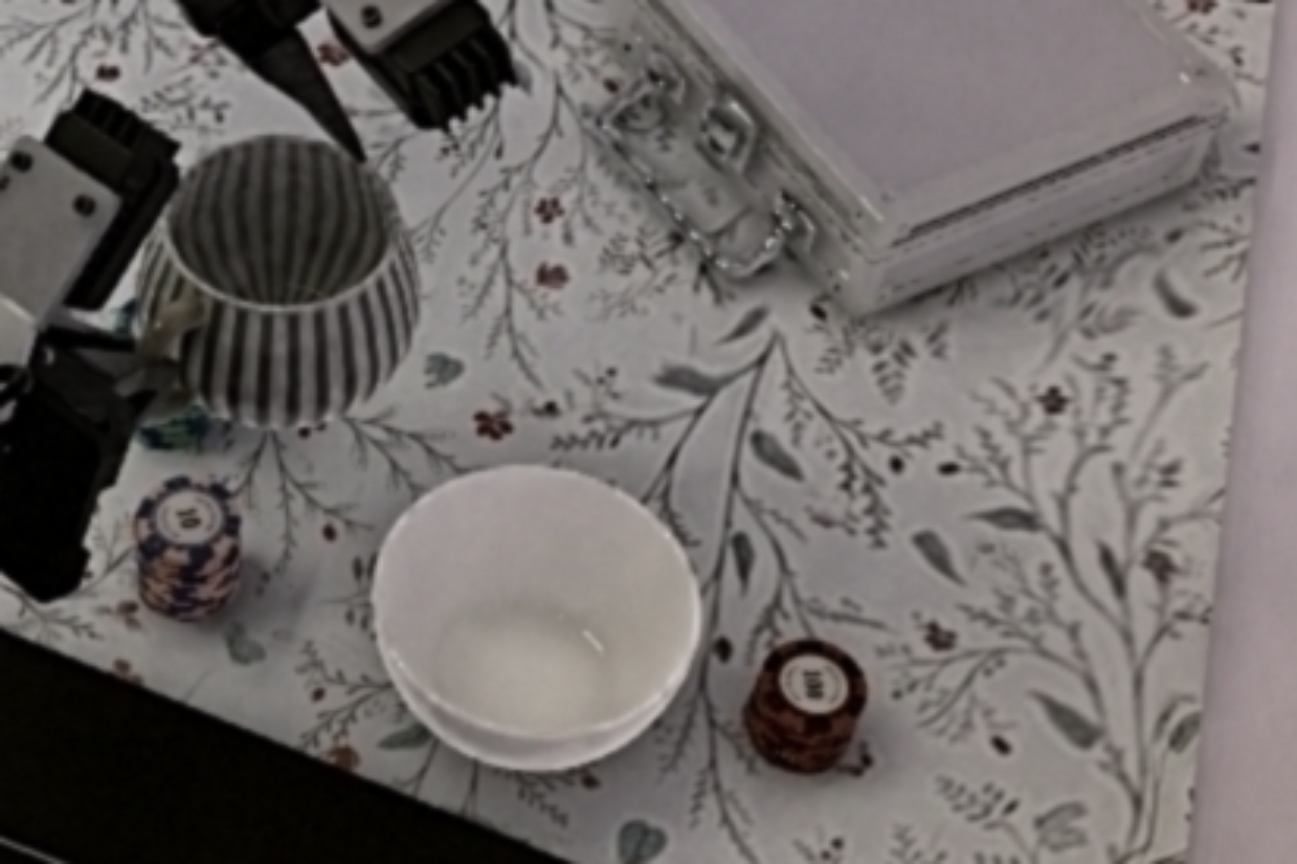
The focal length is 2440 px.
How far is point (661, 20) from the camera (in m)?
1.13
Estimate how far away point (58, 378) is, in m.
0.77
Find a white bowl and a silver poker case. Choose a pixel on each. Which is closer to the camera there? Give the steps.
White bowl: at (535, 655), depth: about 94.8 cm
Silver poker case: at (918, 36), depth: about 110.6 cm
Depths: 94.8 < 110.6
Closer to the camera: white bowl
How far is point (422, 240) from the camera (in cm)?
109.6
